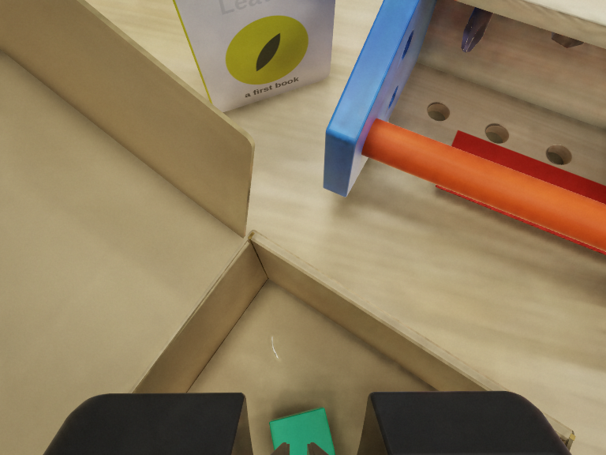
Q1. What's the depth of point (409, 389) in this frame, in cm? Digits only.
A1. 22.0

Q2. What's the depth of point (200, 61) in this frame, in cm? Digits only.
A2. 24.0

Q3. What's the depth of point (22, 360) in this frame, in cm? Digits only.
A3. 15.2

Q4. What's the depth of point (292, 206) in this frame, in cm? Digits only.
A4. 26.2

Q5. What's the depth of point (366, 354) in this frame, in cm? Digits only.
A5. 22.7

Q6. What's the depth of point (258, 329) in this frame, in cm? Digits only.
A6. 23.3

